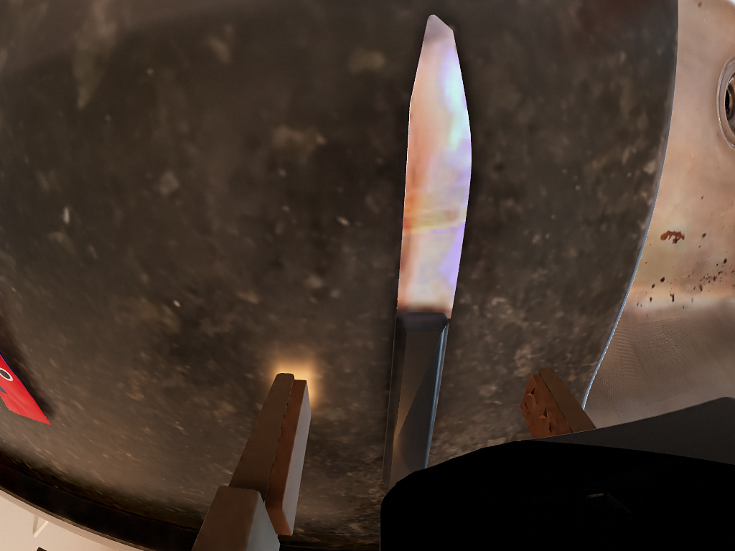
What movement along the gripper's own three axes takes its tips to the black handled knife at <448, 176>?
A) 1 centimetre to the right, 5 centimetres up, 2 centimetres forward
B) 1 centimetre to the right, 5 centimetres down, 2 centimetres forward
A
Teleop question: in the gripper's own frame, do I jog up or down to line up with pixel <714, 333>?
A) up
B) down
B
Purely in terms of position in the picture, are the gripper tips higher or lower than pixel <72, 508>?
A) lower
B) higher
B
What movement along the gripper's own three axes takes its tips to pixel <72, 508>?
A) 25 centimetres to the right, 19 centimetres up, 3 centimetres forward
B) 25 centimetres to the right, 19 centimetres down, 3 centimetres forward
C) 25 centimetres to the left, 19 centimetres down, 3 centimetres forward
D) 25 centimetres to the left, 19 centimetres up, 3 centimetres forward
C
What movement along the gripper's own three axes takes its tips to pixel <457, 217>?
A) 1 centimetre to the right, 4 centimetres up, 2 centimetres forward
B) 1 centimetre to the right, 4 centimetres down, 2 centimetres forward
A
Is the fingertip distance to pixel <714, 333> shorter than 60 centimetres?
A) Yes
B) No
A
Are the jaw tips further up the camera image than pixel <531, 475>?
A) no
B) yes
B
